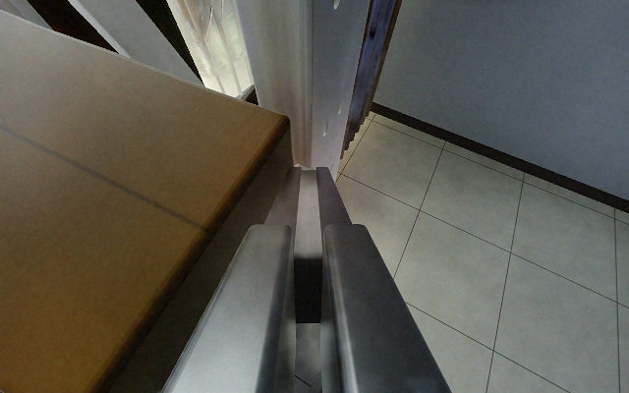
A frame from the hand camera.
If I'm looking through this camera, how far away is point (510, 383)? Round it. 1.2 m
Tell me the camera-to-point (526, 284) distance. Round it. 1.4 m
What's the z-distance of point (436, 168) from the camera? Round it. 1.8 m
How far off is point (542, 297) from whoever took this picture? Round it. 1.4 m
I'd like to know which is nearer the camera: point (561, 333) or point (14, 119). point (14, 119)
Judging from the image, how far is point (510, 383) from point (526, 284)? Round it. 0.6 m
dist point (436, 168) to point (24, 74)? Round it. 2.0 m
